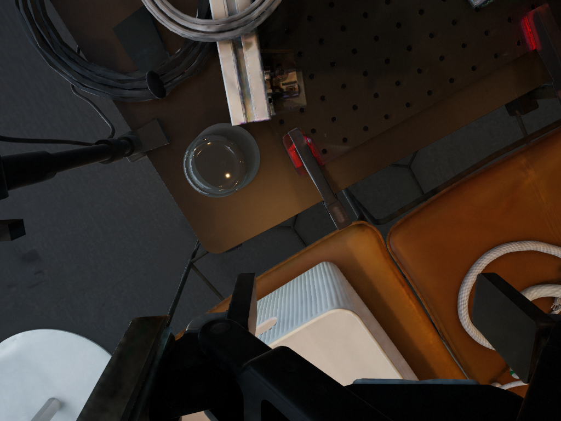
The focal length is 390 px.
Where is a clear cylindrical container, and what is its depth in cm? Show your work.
Pixel: (212, 165)
Endpoints: (197, 136), (245, 185)
Size in pixels = √((245 − 197)² + (185 − 136)²) = 69 px
True size ≈ 6.9 cm
Depth = focal length × true size ÷ size in pixels = 390 × 6.9 ÷ 69 = 39.0 cm
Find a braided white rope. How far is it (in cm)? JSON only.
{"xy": [549, 249], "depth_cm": 57.1}
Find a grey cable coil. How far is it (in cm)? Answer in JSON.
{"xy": [211, 31], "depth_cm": 35.4}
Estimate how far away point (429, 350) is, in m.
0.593
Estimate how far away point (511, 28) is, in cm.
40.1
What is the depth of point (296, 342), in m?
0.602
